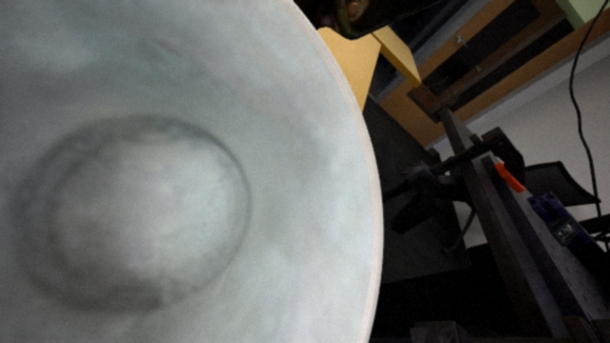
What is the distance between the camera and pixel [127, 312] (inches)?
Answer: 3 inches.
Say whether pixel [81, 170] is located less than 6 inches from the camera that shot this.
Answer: Yes.
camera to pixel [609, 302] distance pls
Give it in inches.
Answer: 10 inches.
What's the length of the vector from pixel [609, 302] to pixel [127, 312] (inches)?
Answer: 19 inches.
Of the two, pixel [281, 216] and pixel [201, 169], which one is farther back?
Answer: Pixel [201, 169].
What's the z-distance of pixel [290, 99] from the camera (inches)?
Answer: 2 inches.
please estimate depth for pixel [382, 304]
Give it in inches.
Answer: 14 inches.
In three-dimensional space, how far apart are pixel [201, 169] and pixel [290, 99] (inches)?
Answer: 3 inches.
